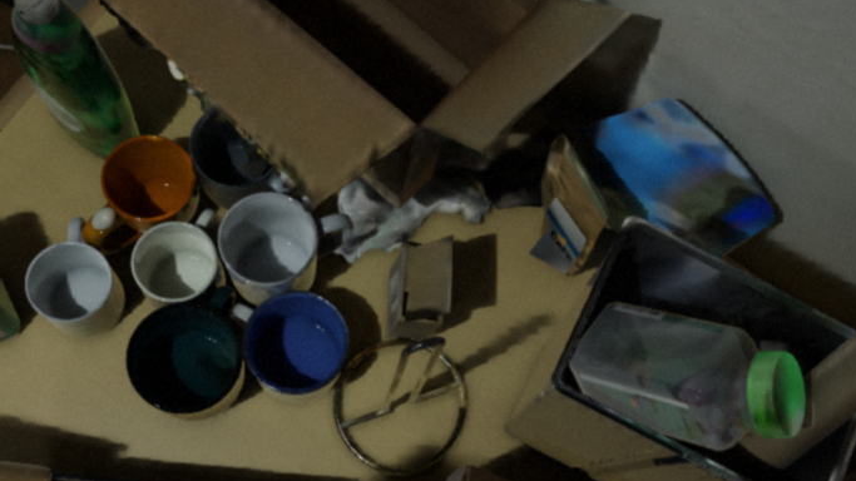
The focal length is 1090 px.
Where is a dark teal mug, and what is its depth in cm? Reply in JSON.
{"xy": [173, 348], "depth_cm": 108.3}
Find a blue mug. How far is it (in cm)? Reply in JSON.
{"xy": [297, 352], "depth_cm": 110.0}
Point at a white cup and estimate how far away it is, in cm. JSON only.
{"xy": [74, 276], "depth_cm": 108.6}
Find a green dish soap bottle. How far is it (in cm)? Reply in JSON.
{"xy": [63, 75], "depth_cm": 93.3}
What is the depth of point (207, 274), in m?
1.106
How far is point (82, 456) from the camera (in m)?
1.051
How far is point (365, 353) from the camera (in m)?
1.104
